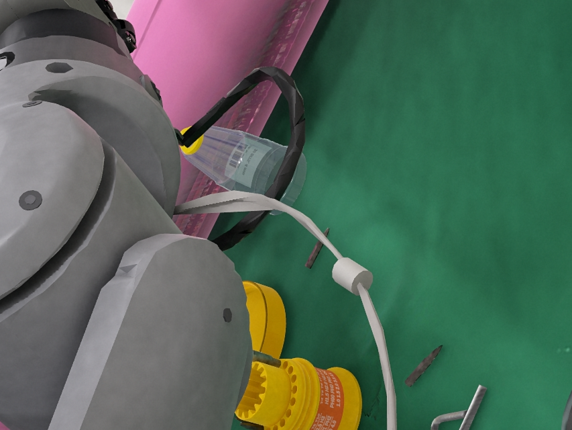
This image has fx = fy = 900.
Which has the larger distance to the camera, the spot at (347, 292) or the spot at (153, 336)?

the spot at (347, 292)

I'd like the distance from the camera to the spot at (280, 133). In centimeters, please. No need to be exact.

66 cm

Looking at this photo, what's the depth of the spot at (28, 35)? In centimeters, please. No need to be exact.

33 cm

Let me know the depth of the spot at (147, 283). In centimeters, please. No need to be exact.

22 cm

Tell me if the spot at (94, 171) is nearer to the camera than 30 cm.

yes

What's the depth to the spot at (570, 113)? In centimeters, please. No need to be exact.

44 cm

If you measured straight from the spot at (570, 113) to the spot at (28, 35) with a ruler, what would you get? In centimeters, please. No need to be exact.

26 cm

